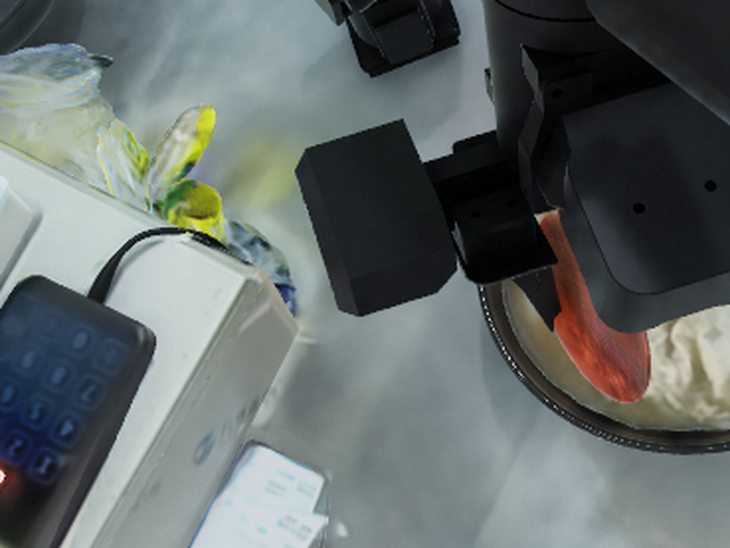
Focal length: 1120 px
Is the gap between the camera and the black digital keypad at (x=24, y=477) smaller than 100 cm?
Yes.
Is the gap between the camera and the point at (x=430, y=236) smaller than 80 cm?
Yes.
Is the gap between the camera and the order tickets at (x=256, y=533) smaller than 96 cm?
Yes.
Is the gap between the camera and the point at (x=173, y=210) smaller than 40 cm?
No.
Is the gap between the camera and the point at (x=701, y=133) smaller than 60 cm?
Yes.
